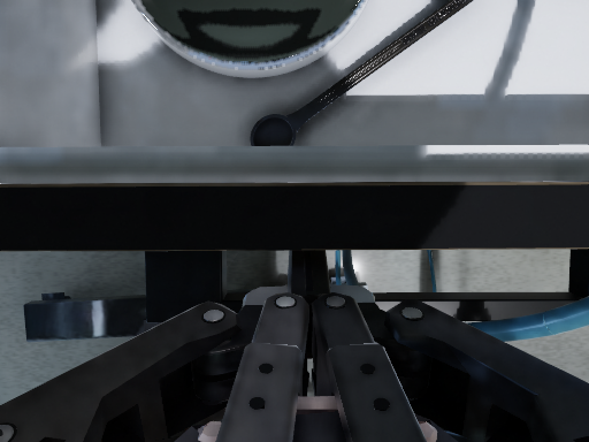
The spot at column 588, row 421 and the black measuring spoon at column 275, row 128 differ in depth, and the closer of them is the spot at column 588, row 421.
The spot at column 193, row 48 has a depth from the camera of 22.2 centimetres.
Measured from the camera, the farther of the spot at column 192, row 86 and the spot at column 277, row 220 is the spot at column 192, row 86.
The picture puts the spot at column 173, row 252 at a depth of 19.5 centimetres.
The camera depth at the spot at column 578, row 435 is 7.9 centimetres.
